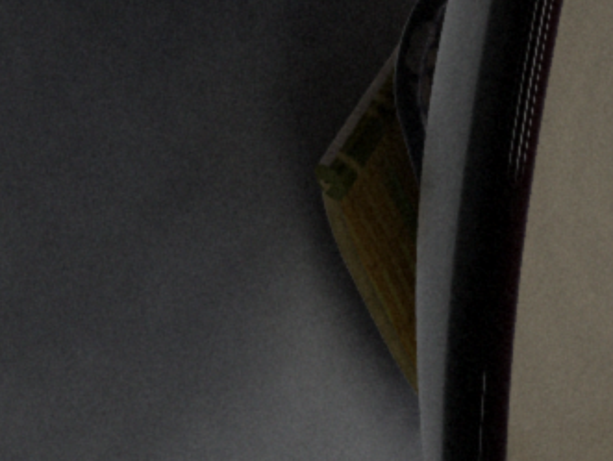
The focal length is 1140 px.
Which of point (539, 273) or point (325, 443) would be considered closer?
point (539, 273)

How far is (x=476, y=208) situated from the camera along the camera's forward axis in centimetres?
7.3

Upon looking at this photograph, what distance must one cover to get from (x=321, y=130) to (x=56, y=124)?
0.295ft

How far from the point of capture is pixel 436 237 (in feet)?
0.278

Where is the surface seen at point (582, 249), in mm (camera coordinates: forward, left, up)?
(153, -38, -3)

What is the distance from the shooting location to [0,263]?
254 millimetres

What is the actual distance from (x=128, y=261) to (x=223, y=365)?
0.050 metres

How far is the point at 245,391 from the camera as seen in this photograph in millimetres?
325

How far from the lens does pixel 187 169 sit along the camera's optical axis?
28.9 centimetres

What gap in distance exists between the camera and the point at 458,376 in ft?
0.250

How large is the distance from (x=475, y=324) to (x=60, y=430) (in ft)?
0.715

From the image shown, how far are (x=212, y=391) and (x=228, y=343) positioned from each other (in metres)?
0.014

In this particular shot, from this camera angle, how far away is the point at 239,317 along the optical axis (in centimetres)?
31.6

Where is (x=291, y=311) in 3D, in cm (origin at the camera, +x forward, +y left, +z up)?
(33.3, 0.4, -2.4)

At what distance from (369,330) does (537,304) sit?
8.64 inches

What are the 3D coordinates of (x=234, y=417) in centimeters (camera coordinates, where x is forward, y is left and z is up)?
(32.4, 2.0, -5.3)

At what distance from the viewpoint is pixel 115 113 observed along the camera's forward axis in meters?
0.268

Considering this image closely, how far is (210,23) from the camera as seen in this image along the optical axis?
283mm

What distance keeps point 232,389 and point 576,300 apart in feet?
0.587
